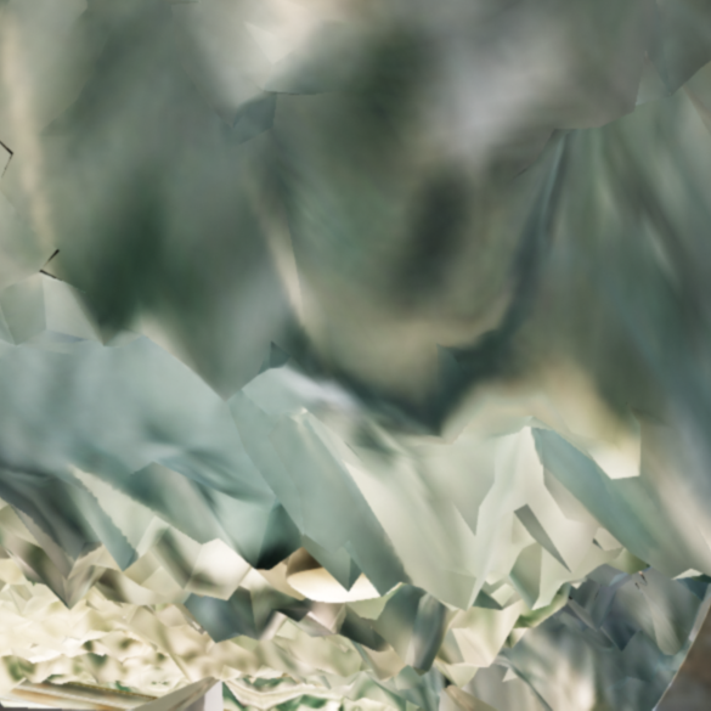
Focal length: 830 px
Could you work out how far sideways the hand must move to line up with the surface at 597,602, in cm? Answer: Probably 8.5 cm right.
Where's the surface at 181,389 relative to the claw, left or right? Answer: Hmm, left.
In 3D, how far are the fingertips from the surface at 710,71, in cm? Answer: Around 12.2 cm, I'd say.
Advance the TCP 20 cm along its approach direction: would it remain short of the surface at 597,602? Answer: Nope.
